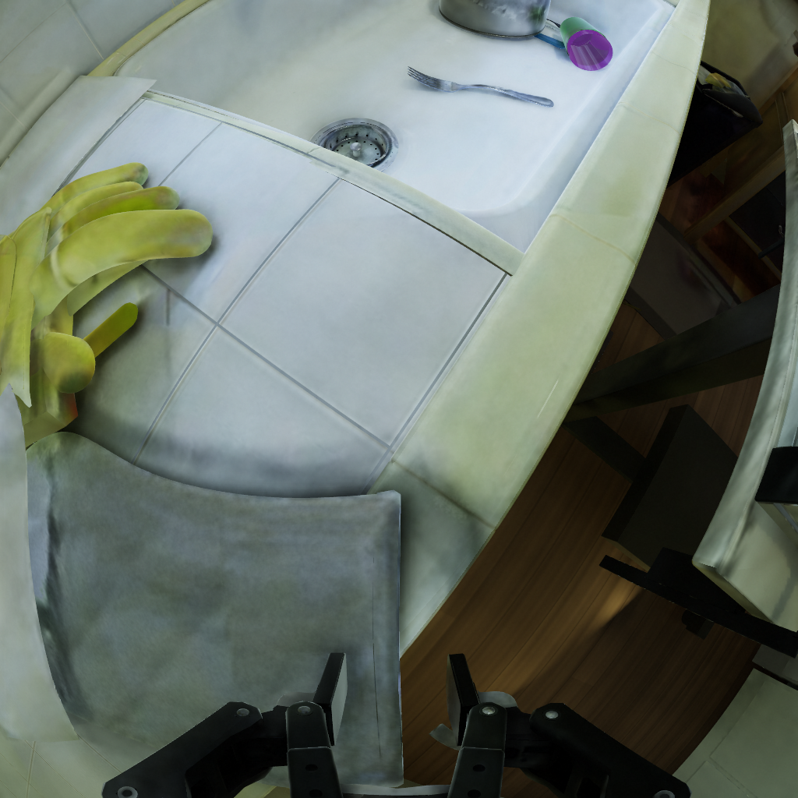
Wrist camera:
1. Is pixel <305, 529> within 30 mm of the gripper's line of approach? Write 1 for yes and 0 for no.
0
2. Is pixel <217, 504> within 50 mm of the gripper's line of approach? Write 1 for yes and 0 for no.
0
3. Operator question: is pixel <164, 350> on the right of the gripper? Write 1 for yes and 0 for no.
0
4. In the wrist-mounted camera's picture, how far above or below the tool's aim does pixel <164, 350> appear?
Up 142 mm.
